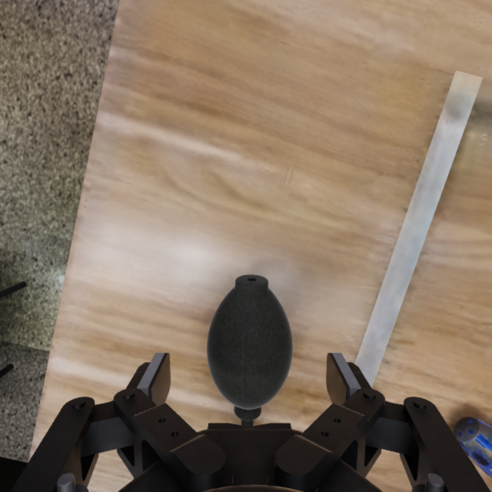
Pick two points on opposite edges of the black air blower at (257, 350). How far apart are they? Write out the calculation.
True size: about 5.1 cm
Edges: (206, 350), (292, 350)
Apparent size = 292 - 206 = 86 px
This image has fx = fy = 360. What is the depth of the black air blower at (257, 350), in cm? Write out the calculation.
Depth = focal length * true size / apparent size = 360 * 5.1 / 86 = 21.3 cm
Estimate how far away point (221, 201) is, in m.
0.238
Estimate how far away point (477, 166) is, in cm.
23.5
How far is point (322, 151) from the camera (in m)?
0.233
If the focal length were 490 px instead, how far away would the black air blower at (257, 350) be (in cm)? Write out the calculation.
Depth = focal length * true size / apparent size = 490 * 5.1 / 86 = 29.1 cm
